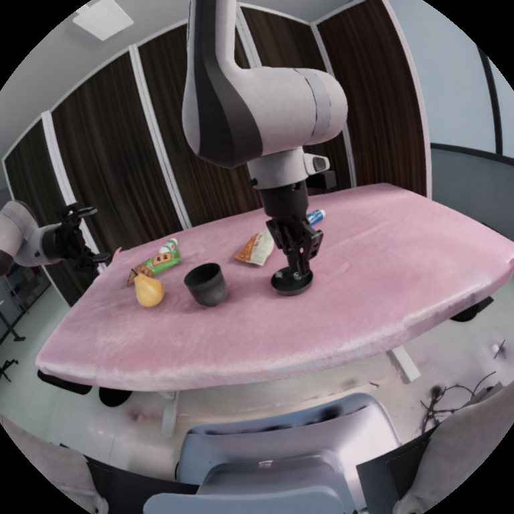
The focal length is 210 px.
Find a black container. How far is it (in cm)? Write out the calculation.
Pixel: (212, 294)
Opposite edges: (191, 294), (224, 277)
Size in the image = √((224 − 191)² + (294 − 277)²) = 37 px
Real size ≈ 7.0 cm
Distance = focal length × real size / size in the image = 210 × 7.0 / 37 = 39.7 cm
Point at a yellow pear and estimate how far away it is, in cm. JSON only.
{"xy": [153, 295], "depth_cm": 43.8}
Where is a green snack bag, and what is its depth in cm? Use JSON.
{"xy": [156, 262], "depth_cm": 60.5}
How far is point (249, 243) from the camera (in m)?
0.547
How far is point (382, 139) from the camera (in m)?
0.834
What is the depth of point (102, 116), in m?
0.675
